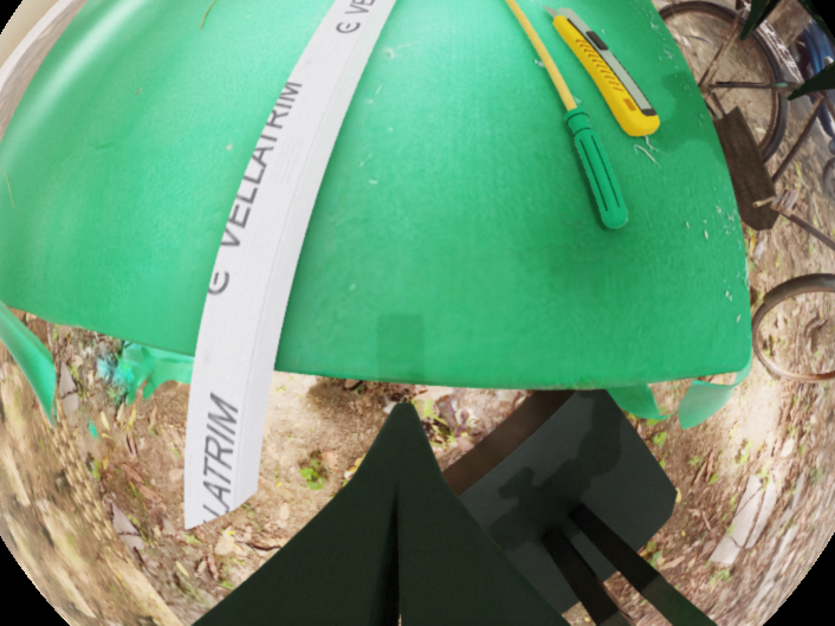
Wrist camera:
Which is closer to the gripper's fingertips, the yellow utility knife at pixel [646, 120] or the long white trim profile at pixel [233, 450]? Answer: long white trim profile
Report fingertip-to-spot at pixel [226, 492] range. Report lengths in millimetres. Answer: 138
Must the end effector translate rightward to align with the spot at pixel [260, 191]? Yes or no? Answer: no
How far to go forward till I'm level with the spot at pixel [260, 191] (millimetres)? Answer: 110
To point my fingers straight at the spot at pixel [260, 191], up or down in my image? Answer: up
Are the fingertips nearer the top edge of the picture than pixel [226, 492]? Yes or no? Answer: yes
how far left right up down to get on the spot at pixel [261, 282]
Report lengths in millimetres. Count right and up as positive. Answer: [-74, 3]
